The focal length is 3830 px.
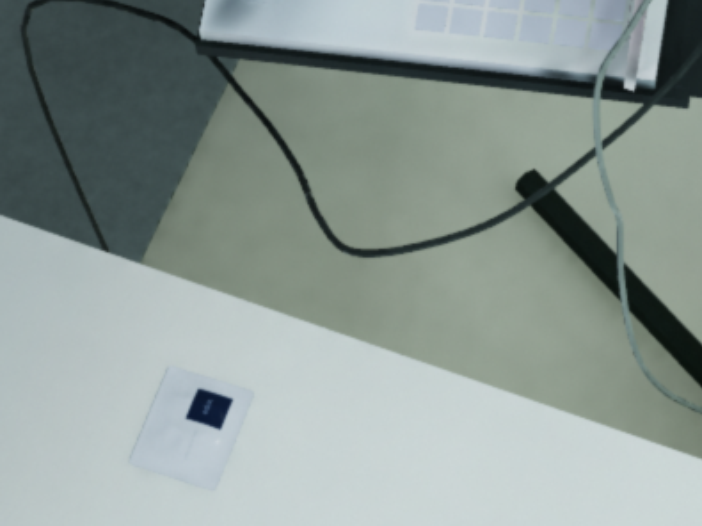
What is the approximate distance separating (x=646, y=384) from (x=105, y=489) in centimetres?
90.2

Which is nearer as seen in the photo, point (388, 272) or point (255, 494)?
point (255, 494)

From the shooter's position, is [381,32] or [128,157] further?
[128,157]

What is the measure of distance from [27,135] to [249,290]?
226 millimetres

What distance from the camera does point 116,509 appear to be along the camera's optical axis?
2107 mm

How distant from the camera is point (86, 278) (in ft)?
7.116

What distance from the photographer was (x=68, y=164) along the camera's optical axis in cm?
270.8

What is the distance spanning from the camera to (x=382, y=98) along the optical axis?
3.058 m

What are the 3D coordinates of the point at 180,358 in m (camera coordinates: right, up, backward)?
(-0.095, -0.053, -2.144)

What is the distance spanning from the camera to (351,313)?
2.978 metres

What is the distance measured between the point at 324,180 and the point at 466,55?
96.2cm

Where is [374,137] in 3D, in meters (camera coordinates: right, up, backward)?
(0.018, 0.100, -3.043)

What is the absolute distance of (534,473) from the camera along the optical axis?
6.897 feet

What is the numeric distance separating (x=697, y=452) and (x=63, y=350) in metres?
0.877

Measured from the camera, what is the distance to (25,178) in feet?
9.967

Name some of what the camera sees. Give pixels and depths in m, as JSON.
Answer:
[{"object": "small white sample packet", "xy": [189, 425], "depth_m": 2.122}]

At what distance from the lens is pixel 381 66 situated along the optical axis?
2.087 meters
